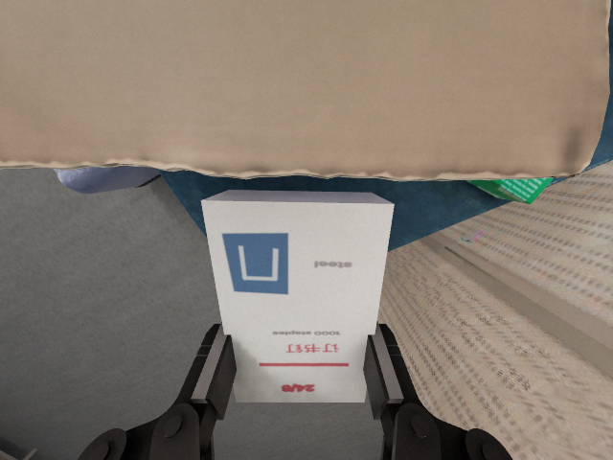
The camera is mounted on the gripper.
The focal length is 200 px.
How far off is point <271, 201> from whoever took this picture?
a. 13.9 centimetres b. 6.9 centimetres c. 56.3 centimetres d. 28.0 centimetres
b.
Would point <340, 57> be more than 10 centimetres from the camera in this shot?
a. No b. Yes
a.
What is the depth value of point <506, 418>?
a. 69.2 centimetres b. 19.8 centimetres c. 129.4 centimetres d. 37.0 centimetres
d.
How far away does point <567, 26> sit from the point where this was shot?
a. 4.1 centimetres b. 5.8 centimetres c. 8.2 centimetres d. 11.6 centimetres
b.
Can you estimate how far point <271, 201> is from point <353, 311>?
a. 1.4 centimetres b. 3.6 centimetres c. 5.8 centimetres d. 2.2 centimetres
c.
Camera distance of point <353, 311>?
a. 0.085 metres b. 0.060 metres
a.
